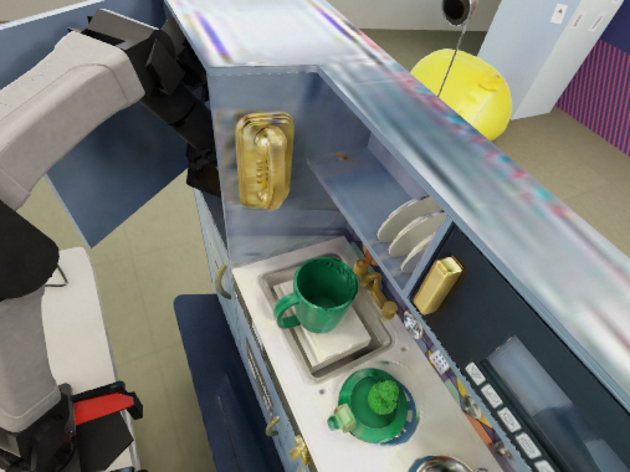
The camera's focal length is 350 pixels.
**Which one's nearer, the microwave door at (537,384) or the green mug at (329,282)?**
microwave door

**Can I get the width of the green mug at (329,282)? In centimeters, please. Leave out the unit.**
9.3

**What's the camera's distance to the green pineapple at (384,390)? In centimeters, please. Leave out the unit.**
46.1

